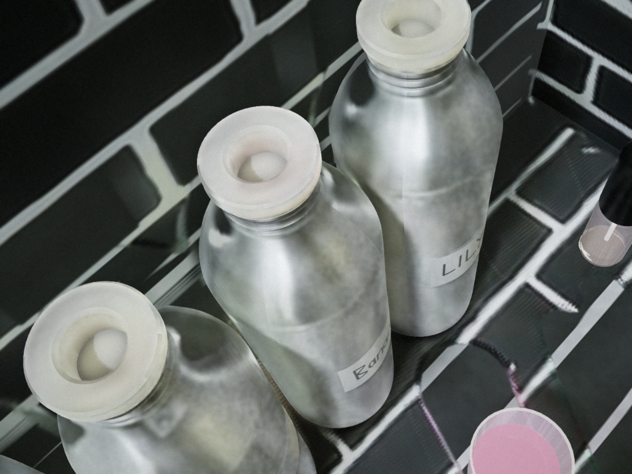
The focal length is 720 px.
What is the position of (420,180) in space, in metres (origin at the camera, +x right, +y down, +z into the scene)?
(0.036, -0.019, 0.245)

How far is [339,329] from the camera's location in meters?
0.244

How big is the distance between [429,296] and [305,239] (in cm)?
13.8

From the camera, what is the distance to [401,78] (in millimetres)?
220

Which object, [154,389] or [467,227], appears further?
[467,227]

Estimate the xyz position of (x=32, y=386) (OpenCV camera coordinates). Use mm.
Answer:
(-67, 35, 170)

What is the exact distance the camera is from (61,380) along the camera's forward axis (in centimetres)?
17.0

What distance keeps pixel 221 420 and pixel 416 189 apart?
0.102 m

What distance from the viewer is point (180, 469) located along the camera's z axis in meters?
0.197

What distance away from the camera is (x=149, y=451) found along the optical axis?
19.0cm

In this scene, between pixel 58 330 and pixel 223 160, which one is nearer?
pixel 58 330

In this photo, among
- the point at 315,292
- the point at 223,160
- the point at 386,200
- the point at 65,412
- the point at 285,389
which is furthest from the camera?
the point at 285,389

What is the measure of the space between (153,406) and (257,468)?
6.0 cm

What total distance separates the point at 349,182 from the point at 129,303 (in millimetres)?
87

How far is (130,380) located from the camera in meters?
0.168

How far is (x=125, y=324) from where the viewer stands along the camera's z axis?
0.577ft

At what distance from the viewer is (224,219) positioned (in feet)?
0.709

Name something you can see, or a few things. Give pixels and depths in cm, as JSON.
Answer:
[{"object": "silver banana bottle", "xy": [331, 330], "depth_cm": 24.1}]
